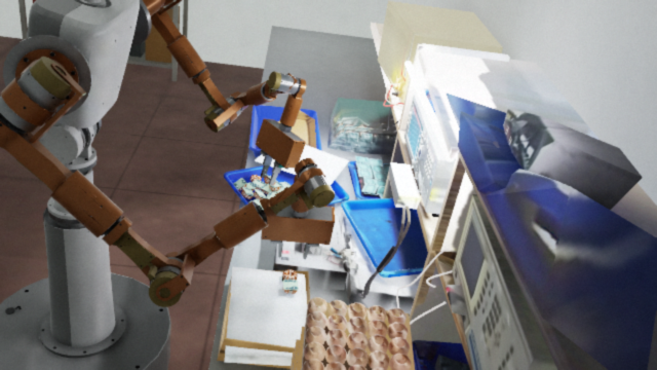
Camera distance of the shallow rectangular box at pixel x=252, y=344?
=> 1352 millimetres.
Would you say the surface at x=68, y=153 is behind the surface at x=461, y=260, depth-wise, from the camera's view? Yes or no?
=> Yes.
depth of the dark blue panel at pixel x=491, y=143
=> 1195 millimetres.
